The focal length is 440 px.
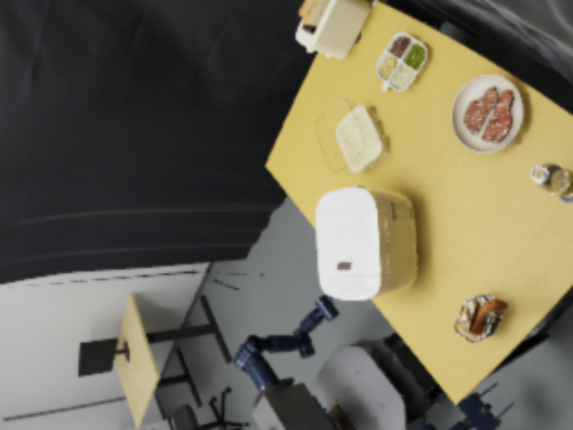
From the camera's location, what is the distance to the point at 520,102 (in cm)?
92.9

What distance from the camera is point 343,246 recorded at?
1.17 m

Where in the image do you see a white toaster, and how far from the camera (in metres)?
(345, 19), 1.323 metres

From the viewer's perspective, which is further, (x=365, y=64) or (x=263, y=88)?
(x=263, y=88)

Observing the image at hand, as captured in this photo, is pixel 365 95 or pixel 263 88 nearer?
pixel 365 95

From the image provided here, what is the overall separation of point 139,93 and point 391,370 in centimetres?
170.7

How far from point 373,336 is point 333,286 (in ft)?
4.04

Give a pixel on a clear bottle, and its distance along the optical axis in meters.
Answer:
(544, 179), 0.708 meters

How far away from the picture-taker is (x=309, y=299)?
8.989 ft

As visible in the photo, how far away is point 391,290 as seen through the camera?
1.11 metres

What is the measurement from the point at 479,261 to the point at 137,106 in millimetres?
1605

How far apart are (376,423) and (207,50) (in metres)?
1.82

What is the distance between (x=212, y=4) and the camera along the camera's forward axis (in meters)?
1.62

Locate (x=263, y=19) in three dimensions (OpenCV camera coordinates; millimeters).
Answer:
(-119, -848, 1765)

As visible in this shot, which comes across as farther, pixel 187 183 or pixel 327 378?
pixel 187 183

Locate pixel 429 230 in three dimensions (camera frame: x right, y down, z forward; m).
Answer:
(0.398, 0.040, 1.167)

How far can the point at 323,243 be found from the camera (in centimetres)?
123.7

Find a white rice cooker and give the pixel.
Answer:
[364, 250]

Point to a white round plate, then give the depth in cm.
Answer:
(480, 82), 102.1 cm

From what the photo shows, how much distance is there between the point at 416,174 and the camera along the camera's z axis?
120.7cm

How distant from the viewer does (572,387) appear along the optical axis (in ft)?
4.55
